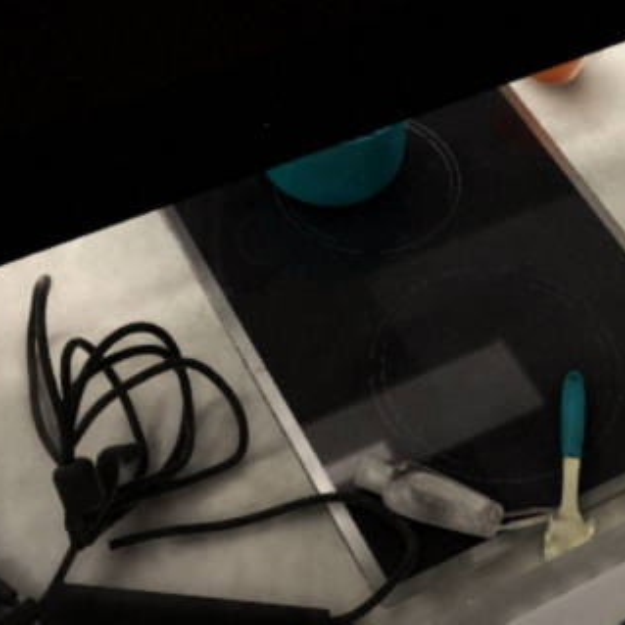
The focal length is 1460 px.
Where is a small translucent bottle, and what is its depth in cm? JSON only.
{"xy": [420, 504], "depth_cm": 92.4}
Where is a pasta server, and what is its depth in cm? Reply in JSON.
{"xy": [573, 433], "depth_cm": 97.6}
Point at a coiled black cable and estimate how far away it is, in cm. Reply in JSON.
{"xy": [87, 494], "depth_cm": 87.8}
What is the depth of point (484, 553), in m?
0.93
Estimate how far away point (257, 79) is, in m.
0.38
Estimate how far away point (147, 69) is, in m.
0.37
